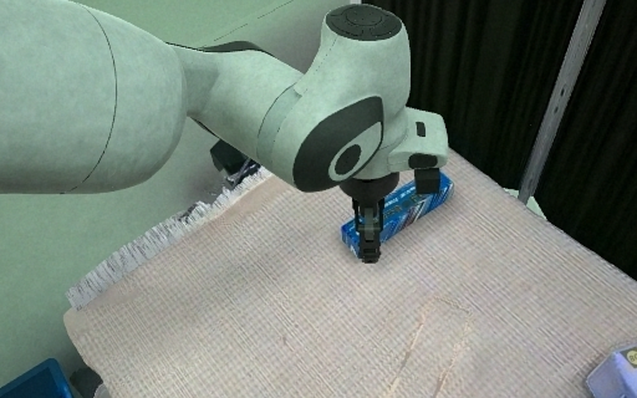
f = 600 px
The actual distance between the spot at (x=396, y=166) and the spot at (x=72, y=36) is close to 15.7 inches.
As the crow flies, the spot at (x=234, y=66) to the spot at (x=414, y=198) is 21.0 inches.
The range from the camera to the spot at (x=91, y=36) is 12.1 inches.
